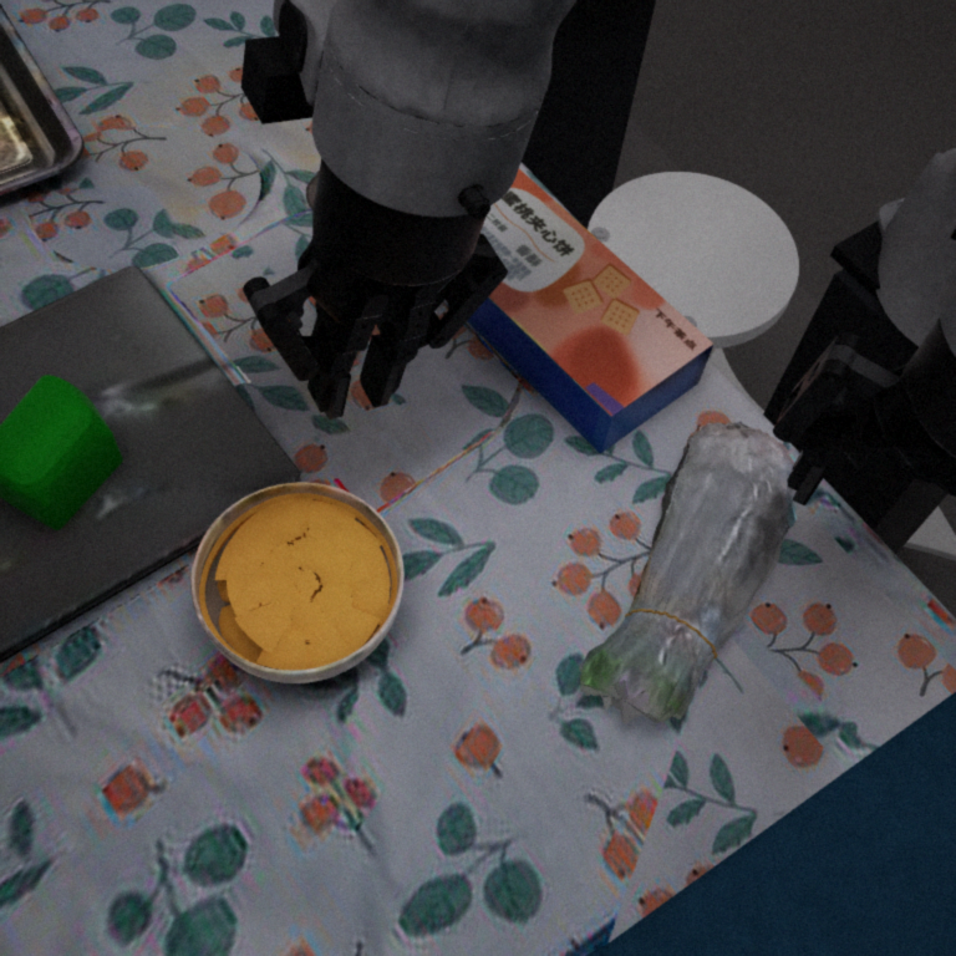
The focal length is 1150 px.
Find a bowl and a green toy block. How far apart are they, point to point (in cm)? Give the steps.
Bowl: pixel (213, 543), depth ≈ 66.5 cm
Green toy block: pixel (35, 479), depth ≈ 65.8 cm
Offset across the image ≈ 10.7 cm
Depth offset = 66.5 − 65.8 = 0.7 cm
Distance = √(offset across the image² + depth offset²) = √(10.7² + 0.7²) = 10.7 cm
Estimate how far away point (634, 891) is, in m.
0.63
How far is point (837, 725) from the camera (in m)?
0.68
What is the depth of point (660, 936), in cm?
61.7
